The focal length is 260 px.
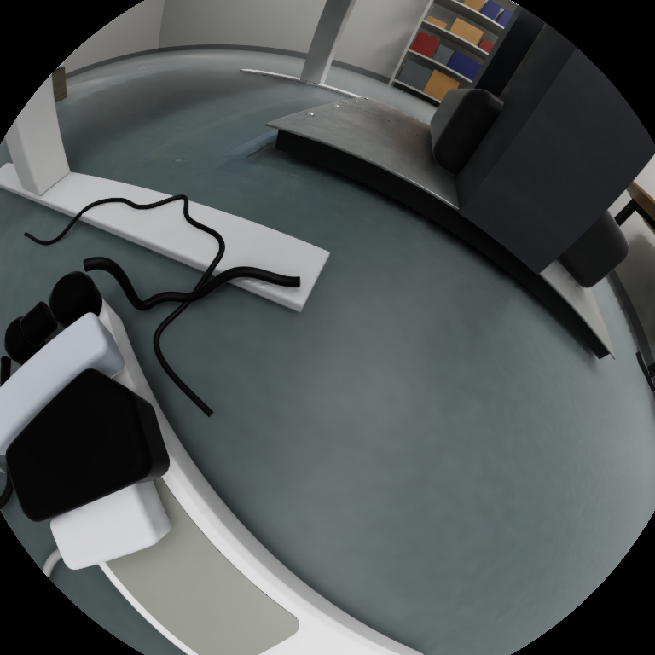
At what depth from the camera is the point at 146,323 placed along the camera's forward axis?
14.1 centimetres

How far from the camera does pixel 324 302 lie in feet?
0.623

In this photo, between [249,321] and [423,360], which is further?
[423,360]

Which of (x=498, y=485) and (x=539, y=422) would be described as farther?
(x=539, y=422)

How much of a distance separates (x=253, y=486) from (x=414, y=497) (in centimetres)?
10.2

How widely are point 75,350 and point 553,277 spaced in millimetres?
495

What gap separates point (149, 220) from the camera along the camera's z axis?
0.532 ft

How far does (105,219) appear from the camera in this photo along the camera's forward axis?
150 mm

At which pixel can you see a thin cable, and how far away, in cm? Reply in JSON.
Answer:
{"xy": [137, 206], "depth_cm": 16.1}

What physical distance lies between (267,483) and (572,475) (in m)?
0.361

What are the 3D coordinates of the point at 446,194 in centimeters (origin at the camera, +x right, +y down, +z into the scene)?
(14.1, -15.8, 25.7)

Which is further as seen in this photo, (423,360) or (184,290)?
(423,360)

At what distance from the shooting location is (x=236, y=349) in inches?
6.04

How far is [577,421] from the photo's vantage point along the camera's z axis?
22.6 centimetres

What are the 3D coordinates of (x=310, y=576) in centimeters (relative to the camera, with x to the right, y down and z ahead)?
(-1.0, 14.0, 9.8)

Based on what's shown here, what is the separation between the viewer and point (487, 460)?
0.164m

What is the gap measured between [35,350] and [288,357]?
15.5cm

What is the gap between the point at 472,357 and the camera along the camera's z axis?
20.9 cm
